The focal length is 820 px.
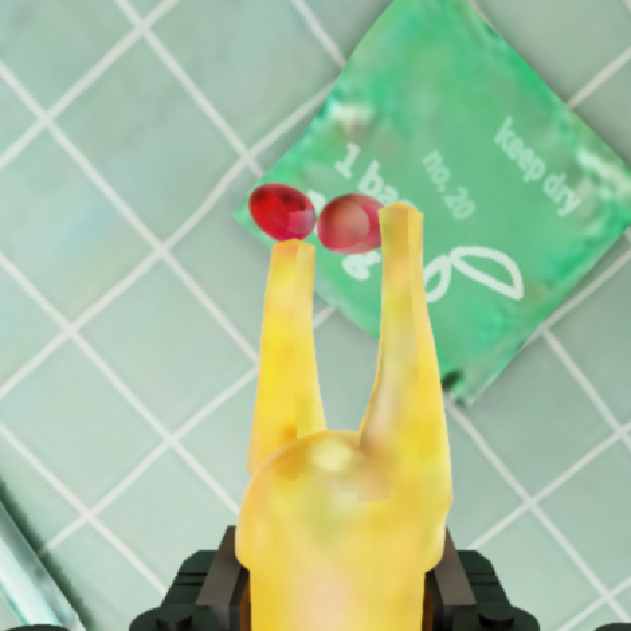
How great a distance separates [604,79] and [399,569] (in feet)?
0.61

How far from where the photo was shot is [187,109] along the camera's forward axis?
0.26m

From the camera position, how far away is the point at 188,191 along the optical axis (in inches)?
10.24

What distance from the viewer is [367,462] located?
0.13 metres

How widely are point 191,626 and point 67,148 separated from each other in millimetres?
184

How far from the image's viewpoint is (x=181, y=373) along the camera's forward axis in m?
0.27

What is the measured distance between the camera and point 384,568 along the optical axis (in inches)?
4.81

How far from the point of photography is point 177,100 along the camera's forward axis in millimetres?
257

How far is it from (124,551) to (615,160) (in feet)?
0.66

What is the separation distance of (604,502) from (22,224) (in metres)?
0.21

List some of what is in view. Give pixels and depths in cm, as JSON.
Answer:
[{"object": "yellow rubber chicken", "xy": [352, 600], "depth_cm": 12.1}]

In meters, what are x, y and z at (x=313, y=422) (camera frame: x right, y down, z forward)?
(0.000, 0.019, 0.142)

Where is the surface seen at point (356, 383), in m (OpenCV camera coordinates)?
(0.014, 0.023, 0.267)

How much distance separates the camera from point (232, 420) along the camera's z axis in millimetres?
269

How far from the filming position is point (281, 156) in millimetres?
258
